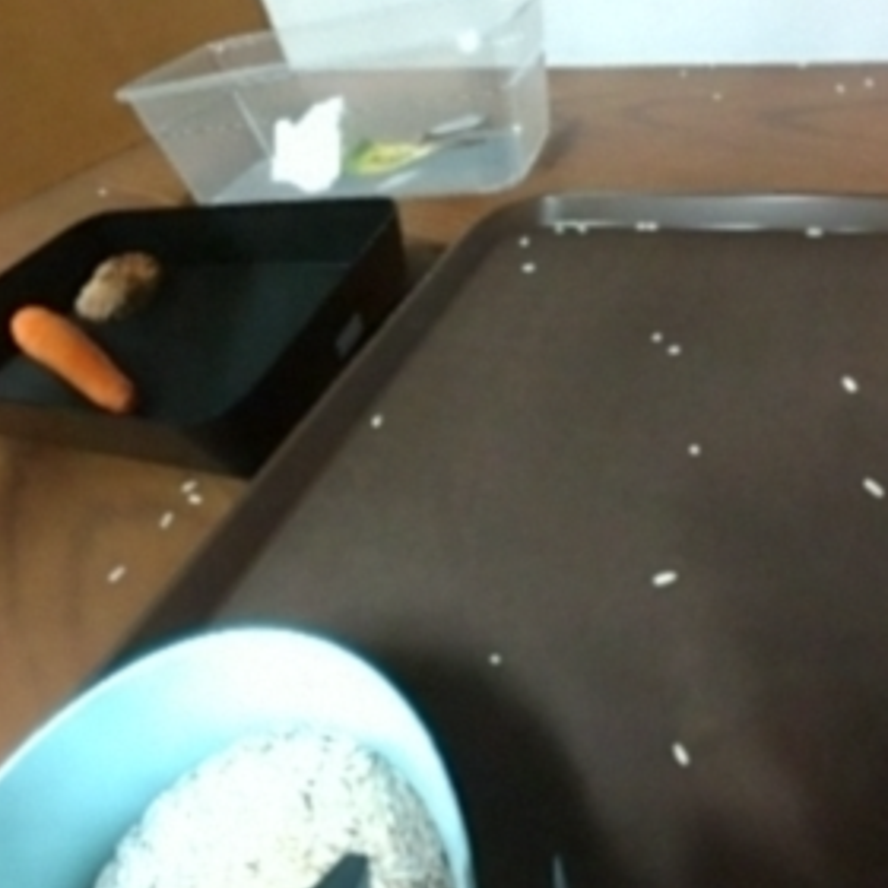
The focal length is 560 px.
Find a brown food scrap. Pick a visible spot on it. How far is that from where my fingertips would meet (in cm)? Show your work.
Where the fingertips would meet: at (462, 885), depth ≈ 9.1 cm
Brown food scrap: at (112, 290), depth ≈ 36.0 cm
Ahead = object depth - fingertip depth = 36.0 - 9.1 = 26.9 cm
Right of the fingertips ≈ -22.8 cm
Down from the fingertips ≈ -15.7 cm
Straight-line distance = sqrt(ahead^2 + right^2 + down^2) = sqrt(26.9^2 + (-22.8)^2 + (-15.7)^2) = 38.6 cm
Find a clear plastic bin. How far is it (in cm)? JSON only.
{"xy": [442, 118], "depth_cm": 36.6}
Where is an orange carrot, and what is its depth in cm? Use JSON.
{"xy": [45, 337], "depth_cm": 31.9}
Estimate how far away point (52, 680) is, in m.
0.20
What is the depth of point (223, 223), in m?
0.38
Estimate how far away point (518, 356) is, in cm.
26.3
